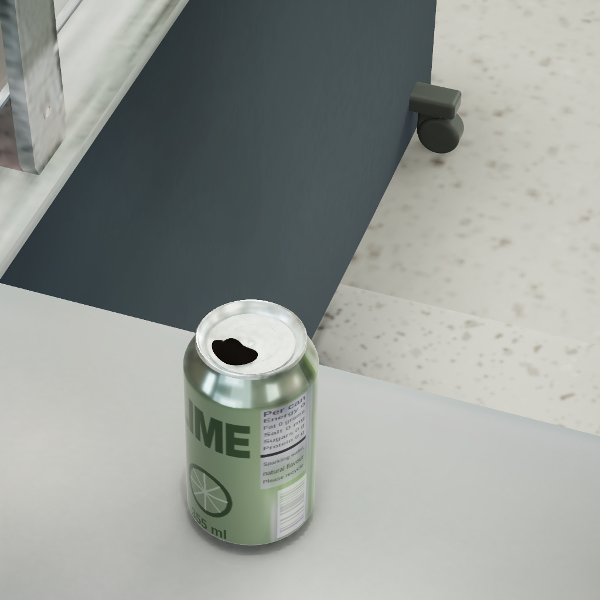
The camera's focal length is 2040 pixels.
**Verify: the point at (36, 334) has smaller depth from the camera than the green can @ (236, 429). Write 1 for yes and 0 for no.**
0

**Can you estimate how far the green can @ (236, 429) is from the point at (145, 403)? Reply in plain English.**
roughly 150 mm

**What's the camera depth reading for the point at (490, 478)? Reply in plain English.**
It's roughly 1065 mm from the lens.

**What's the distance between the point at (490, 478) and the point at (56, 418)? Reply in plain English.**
It's about 234 mm.

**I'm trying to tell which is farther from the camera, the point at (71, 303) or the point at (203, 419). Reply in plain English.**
the point at (71, 303)

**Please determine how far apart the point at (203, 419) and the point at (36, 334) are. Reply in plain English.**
Straight line: 204 mm.

